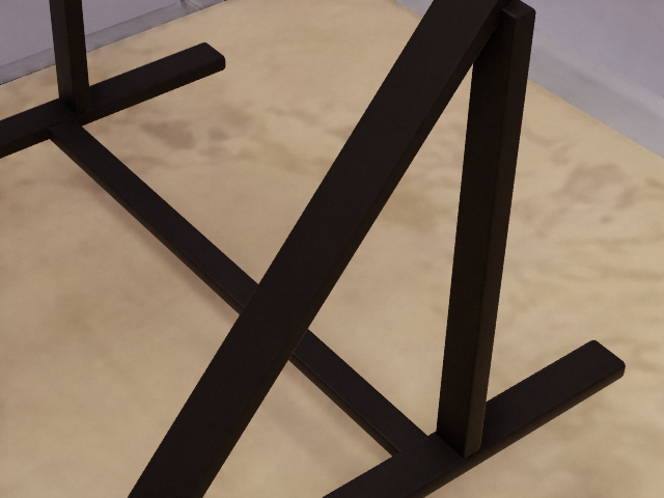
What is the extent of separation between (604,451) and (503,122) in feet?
0.420

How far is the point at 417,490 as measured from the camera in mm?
311

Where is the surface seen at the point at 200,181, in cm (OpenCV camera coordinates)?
(-3.8, -2.0, 44.8)

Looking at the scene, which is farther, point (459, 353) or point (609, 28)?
point (609, 28)

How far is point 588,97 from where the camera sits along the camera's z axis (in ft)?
1.702

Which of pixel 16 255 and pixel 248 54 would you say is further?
pixel 248 54

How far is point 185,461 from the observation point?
0.265 m

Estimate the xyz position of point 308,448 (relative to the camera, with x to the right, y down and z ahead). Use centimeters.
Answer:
(-0.5, 4.7, 36.4)

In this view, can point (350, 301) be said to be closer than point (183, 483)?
No

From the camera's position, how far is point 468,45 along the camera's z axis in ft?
0.828

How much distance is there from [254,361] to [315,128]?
0.217m

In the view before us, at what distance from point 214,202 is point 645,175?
0.415 ft

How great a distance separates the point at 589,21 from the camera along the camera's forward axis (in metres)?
0.533

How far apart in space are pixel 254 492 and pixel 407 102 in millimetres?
129

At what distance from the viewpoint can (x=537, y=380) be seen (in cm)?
33.6

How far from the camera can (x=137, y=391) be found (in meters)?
0.378

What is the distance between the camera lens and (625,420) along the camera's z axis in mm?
374
